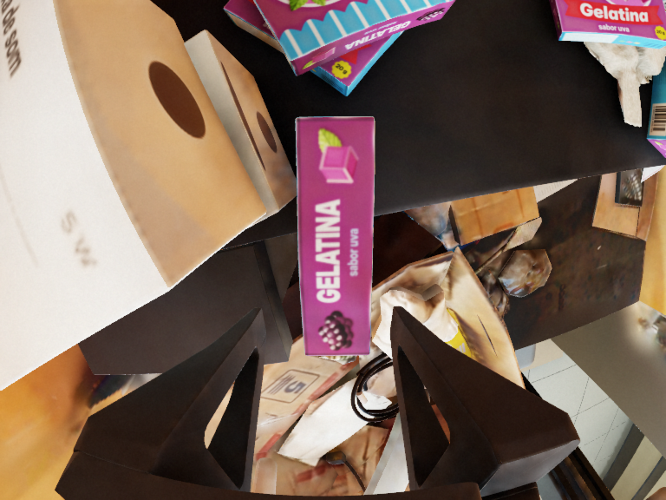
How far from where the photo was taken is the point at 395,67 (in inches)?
6.70

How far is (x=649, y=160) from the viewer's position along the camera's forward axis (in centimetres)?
17.7

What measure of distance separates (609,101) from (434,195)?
0.179 m

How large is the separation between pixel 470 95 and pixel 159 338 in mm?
285

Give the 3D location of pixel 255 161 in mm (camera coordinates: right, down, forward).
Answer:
(-28, -32, 111)

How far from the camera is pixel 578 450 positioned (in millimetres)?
453

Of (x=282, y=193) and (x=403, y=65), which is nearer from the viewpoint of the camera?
(x=282, y=193)

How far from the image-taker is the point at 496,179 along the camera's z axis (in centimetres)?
18.8

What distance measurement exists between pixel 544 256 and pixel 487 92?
524 millimetres

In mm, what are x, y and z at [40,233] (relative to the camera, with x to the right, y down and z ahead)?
(-52, -3, 40)

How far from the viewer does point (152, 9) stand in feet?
0.248

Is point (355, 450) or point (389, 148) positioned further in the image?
point (355, 450)

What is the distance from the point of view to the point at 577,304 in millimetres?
628

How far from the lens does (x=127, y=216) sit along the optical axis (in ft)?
0.132

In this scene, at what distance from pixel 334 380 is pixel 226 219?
35.6 centimetres

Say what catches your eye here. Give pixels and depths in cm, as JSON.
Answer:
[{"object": "gelatin box", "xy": [334, 301], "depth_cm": 11.4}, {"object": "crumpled wrapping", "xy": [522, 275], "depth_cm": 55.4}]

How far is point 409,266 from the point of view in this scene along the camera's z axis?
28.0 cm

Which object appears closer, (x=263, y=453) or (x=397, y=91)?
(x=397, y=91)
